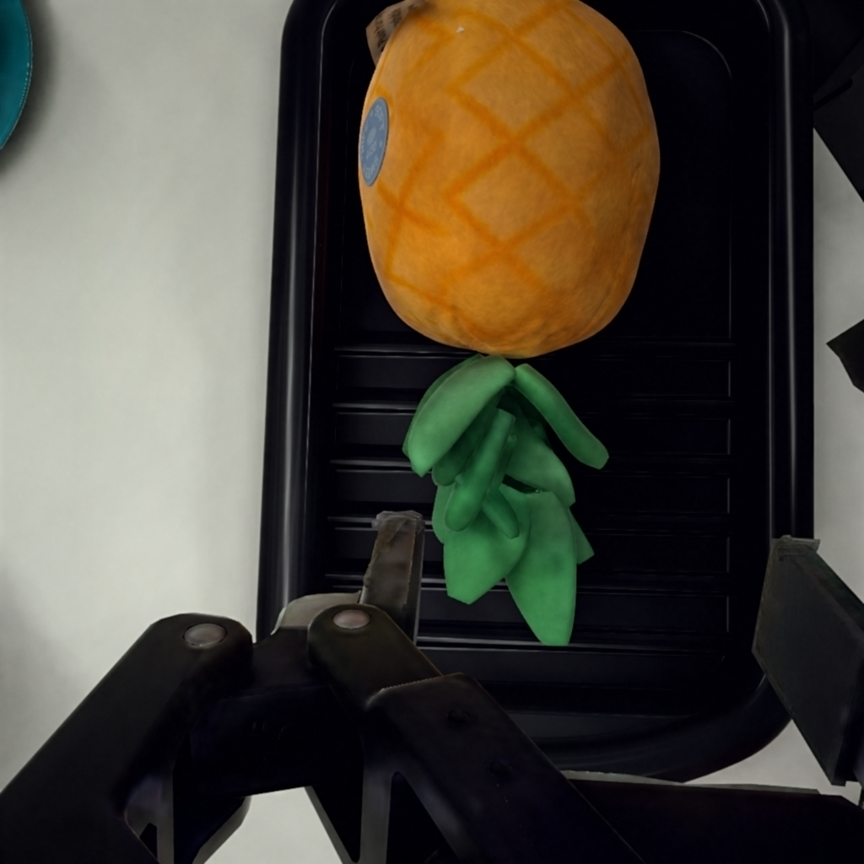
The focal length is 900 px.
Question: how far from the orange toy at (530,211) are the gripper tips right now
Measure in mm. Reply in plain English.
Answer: From the end effector fingertips to the orange toy at (530,211) it is 84 millimetres.

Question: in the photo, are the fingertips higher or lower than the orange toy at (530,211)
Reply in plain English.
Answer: In the photo, the fingertips appear lower than the orange toy at (530,211).

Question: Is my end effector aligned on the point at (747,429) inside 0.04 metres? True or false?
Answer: False

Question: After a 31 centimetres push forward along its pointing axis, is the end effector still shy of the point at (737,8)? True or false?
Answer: False

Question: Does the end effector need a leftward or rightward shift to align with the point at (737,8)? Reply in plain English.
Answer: The lateral correction needed for the point at (737,8) is to the right.

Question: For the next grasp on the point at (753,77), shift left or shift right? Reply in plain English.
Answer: Relative to the end effector, the point at (753,77) falls on the right.

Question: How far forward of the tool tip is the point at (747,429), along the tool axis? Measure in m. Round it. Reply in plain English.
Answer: The forward distance from the fingertips along the gripper's pointing direction to the point at (747,429) is 0.10 metres.

